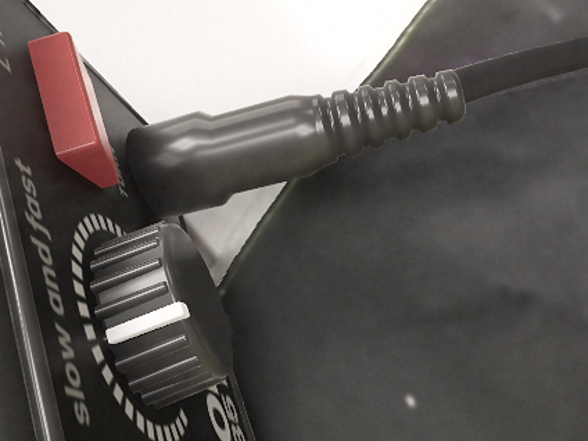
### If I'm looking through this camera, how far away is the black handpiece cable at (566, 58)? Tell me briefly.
Maybe 113 mm.

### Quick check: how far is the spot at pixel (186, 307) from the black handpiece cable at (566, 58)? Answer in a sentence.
That's roughly 80 mm.

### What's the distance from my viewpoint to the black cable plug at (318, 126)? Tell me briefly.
103 mm.

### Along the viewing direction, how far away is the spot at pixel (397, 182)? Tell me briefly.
Roughly 136 mm.

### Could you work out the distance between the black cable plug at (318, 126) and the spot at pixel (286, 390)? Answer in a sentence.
I'd say 53 mm.

